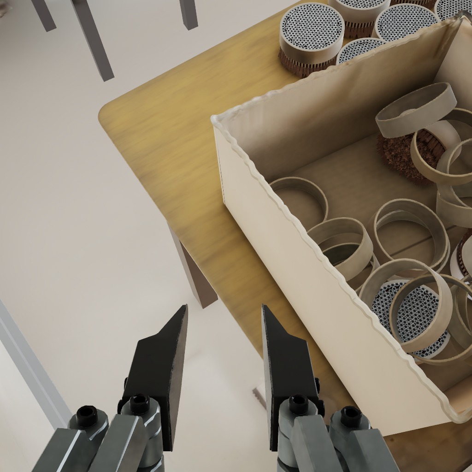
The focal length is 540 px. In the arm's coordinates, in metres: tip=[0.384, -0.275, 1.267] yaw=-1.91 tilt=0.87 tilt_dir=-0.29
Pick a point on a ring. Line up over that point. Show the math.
Ring: pixel (438, 330)
Going straight down, the gripper lands at: (260, 467)
Offset right in the picture ≈ 0.178 m
Offset up in the picture ≈ 0.076 m
Picture right, in the arm's axes = (cos(yaw), sin(yaw)) = (cos(-1.91), sin(-1.91)) = (-0.333, -0.943)
Picture up, in the arm's axes = (-sin(yaw), cos(yaw)) = (0.943, -0.333)
Move = offset right × picture right + offset up × picture up = 0.178 × (-0.333, -0.943) + 0.076 × (0.943, -0.333) = (0.012, -0.193) m
Goal = tip + move = (0.384, -0.275) + (0.012, -0.193) = (0.396, -0.468) m
Length of the move = √(0.012² + (-0.193)²) = 0.193 m
Lined up already (within 0.02 m)? 0.193 ≥ 0.02, so no
